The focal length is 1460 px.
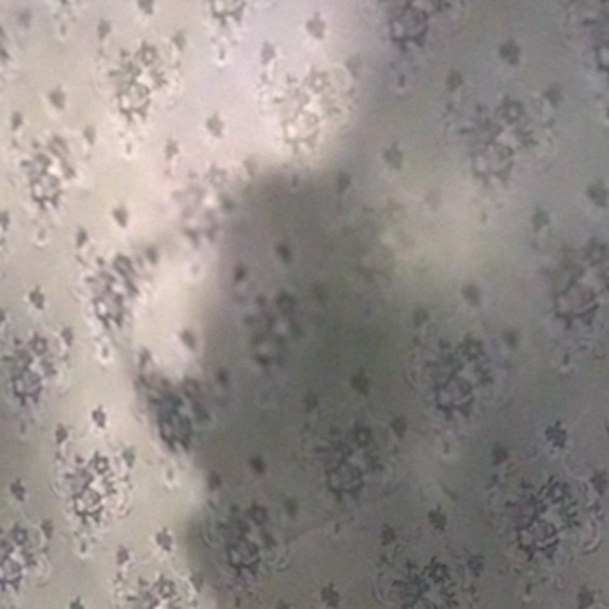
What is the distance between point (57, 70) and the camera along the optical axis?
901mm

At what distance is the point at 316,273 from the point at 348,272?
0.02 meters

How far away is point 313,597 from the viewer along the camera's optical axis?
2.826 feet

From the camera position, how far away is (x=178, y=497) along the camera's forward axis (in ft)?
2.94

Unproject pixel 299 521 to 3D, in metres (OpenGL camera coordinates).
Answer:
(-0.003, -0.127, -0.859)

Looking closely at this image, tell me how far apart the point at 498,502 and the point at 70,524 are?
29.4 cm

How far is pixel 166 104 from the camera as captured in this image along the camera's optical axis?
867 millimetres

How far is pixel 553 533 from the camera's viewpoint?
2.579ft

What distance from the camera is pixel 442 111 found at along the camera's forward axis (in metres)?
0.79

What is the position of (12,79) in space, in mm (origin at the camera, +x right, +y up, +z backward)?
(-186, 143, -918)

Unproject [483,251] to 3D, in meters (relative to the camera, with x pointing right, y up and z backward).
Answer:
(0.096, 0.028, -0.784)

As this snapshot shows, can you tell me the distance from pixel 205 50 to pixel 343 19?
92 mm

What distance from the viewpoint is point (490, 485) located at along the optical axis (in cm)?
80.0

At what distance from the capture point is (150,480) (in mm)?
906

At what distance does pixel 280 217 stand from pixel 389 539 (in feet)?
0.64

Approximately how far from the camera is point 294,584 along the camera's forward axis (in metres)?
0.87
